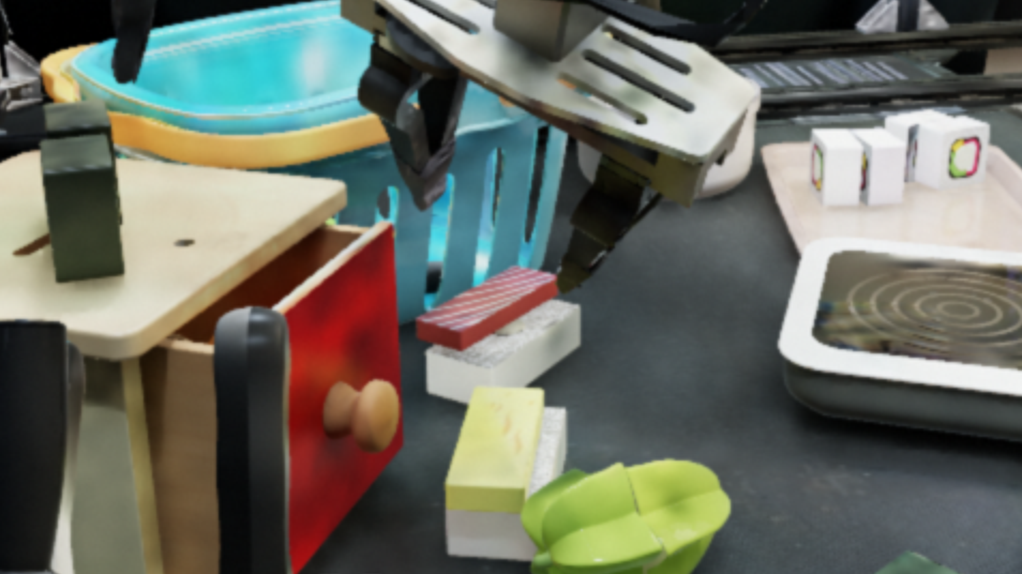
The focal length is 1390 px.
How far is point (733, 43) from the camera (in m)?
1.171
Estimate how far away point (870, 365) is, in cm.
55.1
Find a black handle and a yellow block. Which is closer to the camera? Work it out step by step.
Black handle: at (251, 504), depth ~ 25.0 cm
Yellow block: at (478, 474), depth ~ 47.9 cm
Comparison: 25.0 < 47.9
Closer to the camera: black handle
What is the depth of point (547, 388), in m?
0.613
